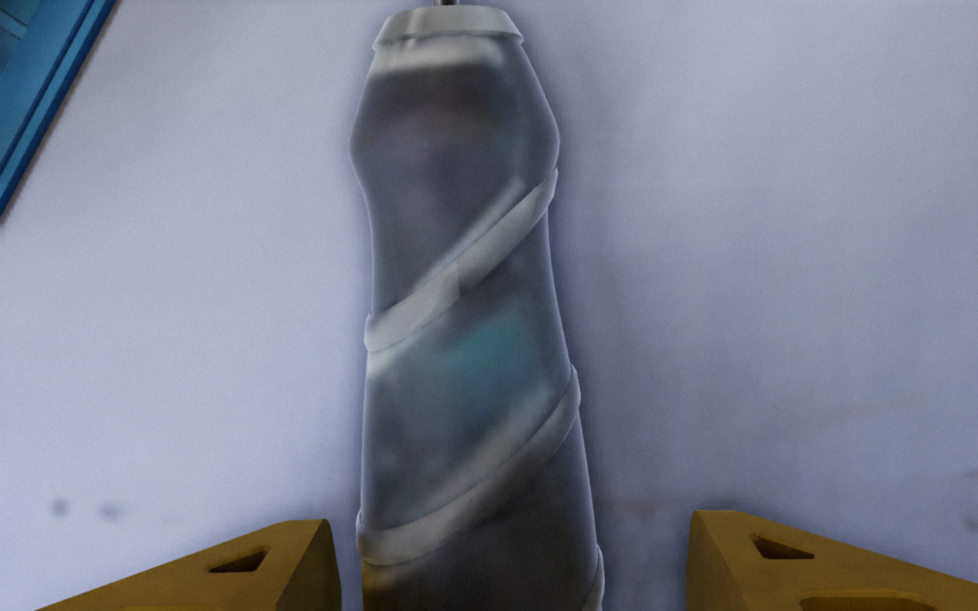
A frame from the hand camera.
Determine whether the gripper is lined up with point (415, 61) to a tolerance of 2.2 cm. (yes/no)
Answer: no
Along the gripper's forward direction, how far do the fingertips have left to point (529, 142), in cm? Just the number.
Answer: 0.6
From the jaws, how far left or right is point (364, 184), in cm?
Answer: 1.5 to the left
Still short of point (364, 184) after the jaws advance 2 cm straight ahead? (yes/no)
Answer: no
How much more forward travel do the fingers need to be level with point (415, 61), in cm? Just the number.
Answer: 0.9
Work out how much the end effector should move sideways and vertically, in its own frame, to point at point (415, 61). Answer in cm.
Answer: 0.9 to the left, then 5.1 up
